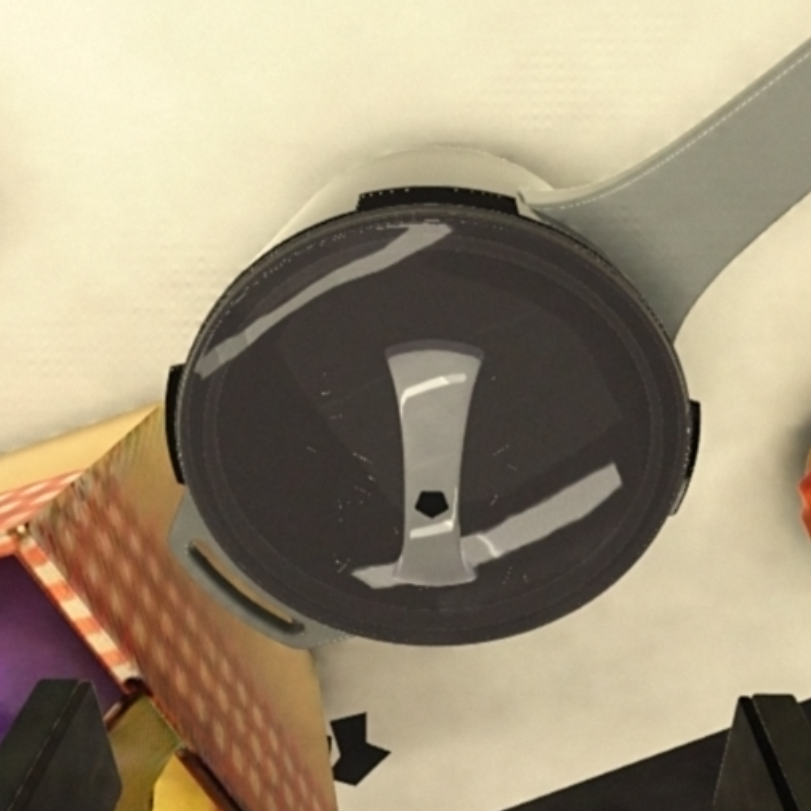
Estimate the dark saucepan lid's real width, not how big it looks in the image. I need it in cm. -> 10.8
